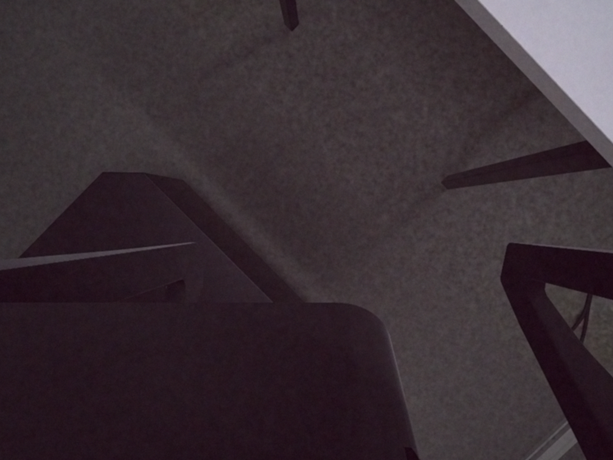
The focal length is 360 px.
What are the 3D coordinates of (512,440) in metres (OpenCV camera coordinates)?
(0.604, 0.615, 1.024)

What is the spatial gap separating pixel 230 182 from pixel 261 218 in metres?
0.131

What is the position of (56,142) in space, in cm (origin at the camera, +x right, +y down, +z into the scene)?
(-68.7, -24.1, 103.9)

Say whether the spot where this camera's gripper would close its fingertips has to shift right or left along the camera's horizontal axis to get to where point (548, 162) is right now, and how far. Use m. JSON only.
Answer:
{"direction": "right", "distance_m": 0.336}

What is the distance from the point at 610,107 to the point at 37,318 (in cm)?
38.5

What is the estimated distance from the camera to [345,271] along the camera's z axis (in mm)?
1019

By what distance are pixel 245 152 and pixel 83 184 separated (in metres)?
0.459

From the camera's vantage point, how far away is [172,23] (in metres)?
1.001

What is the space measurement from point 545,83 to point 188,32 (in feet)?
3.176

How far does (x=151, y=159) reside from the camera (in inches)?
40.47

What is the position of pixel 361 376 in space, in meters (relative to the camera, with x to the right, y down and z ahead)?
(0.004, 0.012, 0.028)

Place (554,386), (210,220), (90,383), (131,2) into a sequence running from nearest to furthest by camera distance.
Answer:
(90,383) → (554,386) → (210,220) → (131,2)

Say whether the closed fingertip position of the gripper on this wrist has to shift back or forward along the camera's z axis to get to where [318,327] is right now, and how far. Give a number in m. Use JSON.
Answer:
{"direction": "back", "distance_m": 0.084}

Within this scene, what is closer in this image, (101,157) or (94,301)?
(94,301)

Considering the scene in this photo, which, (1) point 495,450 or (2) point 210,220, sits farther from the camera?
(1) point 495,450

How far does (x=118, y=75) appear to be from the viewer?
40.07 inches

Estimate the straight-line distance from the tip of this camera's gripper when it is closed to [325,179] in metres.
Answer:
0.900

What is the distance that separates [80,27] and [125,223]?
62.3 centimetres

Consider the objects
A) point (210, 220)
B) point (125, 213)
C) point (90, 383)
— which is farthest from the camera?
point (210, 220)

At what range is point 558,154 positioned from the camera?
1.605 ft

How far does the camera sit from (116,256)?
2.98 inches

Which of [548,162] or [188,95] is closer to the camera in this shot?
[548,162]

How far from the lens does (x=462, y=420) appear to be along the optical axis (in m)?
1.028

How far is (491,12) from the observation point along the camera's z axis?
0.283m

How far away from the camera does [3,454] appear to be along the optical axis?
1.04 inches

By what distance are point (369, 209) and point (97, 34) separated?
880 mm

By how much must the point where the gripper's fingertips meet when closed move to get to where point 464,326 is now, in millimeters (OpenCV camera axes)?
(438, 267, 892)
